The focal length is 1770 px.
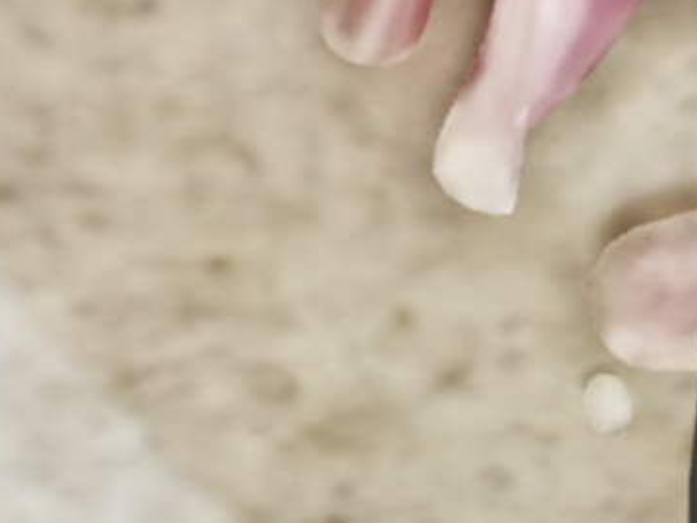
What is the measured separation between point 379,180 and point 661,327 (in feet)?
0.088

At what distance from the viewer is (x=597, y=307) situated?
5.86 inches

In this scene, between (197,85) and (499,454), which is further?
(499,454)

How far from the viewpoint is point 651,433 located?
0.532 feet

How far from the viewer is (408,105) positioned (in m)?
0.142

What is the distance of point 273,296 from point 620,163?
32 millimetres

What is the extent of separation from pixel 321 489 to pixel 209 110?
0.042 meters

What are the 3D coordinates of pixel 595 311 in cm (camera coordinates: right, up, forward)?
(2.1, -0.4, 14.9)

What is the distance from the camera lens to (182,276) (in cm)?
15.1

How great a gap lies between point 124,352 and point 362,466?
0.025 metres

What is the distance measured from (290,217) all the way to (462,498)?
0.116 ft

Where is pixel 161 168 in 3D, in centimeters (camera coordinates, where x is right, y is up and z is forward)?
(-1.5, 0.8, 14.5)

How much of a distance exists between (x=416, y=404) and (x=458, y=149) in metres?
0.032

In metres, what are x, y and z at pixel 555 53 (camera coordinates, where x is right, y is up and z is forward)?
(0.016, 0.016, 0.134)

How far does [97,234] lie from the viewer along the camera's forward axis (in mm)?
149

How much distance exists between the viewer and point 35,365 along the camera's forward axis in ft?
0.514

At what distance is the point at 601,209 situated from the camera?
0.487ft

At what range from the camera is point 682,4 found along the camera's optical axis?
0.452ft

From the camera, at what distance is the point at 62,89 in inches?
5.54
